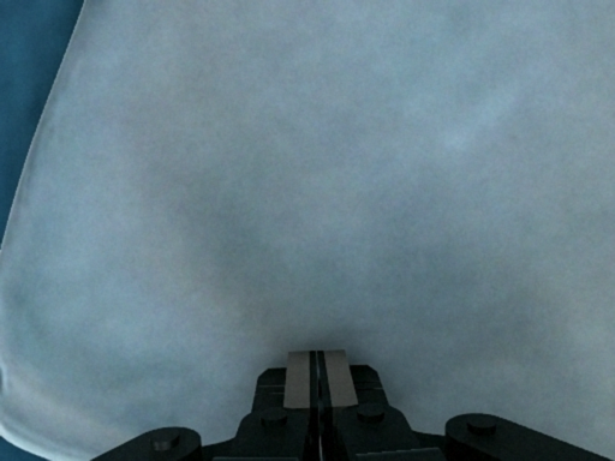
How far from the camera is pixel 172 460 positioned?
10.0cm

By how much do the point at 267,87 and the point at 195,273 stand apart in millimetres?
45

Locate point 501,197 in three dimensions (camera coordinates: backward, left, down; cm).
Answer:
(-14.2, -4.3, -0.7)

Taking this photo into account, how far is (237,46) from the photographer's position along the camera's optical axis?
14.0 centimetres

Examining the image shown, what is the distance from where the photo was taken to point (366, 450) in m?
0.10

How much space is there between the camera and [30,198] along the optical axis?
0.489 ft

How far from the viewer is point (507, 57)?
0.14 m

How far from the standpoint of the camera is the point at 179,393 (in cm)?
15.3

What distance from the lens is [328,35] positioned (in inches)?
5.43

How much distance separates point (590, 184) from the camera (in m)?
0.14

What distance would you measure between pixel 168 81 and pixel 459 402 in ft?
0.33

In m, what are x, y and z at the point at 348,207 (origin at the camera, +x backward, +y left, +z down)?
(-0.143, -0.009, -0.005)

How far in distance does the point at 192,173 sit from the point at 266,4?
4.1 cm

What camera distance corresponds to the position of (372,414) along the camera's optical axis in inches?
4.32

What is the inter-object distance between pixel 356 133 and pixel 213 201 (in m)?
0.04

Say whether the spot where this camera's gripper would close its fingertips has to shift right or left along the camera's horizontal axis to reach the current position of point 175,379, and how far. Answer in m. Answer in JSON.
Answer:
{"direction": "left", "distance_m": 0.034}

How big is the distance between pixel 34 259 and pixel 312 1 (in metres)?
0.09

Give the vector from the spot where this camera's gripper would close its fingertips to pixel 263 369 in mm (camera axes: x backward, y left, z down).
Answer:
(-1, 13, -6)

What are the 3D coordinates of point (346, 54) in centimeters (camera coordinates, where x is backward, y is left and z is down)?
(-13.8, -0.9, -3.8)

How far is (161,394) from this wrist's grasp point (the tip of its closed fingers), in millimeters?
38
